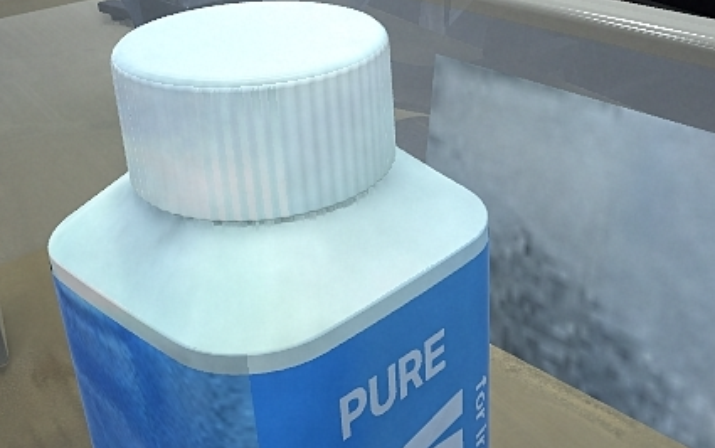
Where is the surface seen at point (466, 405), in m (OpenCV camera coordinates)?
(0.018, 0.030, 0.155)

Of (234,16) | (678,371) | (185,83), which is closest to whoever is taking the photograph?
(185,83)

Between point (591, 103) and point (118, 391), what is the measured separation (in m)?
0.11

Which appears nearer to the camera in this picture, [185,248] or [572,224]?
[185,248]

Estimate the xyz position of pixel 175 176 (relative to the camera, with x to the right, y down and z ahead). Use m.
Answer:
(-0.024, -0.007, 0.128)

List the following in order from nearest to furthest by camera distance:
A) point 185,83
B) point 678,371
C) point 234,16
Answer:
point 185,83 < point 234,16 < point 678,371

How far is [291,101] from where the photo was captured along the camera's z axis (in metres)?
0.12

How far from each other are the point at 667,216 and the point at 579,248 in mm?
24

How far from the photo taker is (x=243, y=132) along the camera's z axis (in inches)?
4.80

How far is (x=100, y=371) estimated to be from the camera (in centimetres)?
14.7

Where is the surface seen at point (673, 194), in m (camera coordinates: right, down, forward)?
(0.063, -0.006, 0.178)

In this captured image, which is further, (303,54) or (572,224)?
(572,224)

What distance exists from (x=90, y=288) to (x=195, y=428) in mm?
26

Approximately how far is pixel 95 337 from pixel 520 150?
0.10 metres

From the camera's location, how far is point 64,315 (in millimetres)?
150

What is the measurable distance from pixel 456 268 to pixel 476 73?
0.08 metres

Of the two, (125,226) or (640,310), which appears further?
(640,310)

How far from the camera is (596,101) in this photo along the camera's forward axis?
0.612ft

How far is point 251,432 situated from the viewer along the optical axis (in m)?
0.13

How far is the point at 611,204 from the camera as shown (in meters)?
0.19

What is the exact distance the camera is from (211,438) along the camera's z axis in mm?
129

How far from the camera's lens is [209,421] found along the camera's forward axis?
0.13 metres
